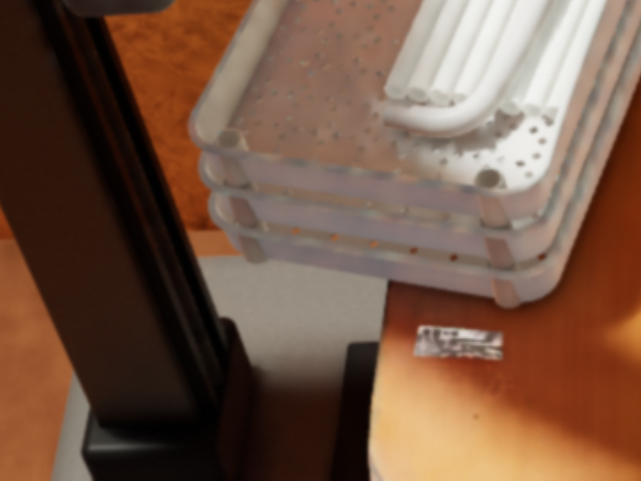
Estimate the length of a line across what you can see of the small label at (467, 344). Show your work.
True size ≈ 6.5 cm
Edge pixels: (415, 340), (501, 347)
Apparent size = √((501 − 415)² + (347 − 340)²) = 86 px
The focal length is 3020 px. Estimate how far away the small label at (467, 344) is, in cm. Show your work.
Distance = focal length × true size / apparent size = 3020 × 6.5 / 86 = 228.3 cm
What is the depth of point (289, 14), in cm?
234.2
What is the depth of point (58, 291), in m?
2.639
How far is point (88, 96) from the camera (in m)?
2.448
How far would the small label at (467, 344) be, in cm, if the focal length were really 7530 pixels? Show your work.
Distance = focal length × true size / apparent size = 7530 × 6.5 / 86 = 569.1 cm
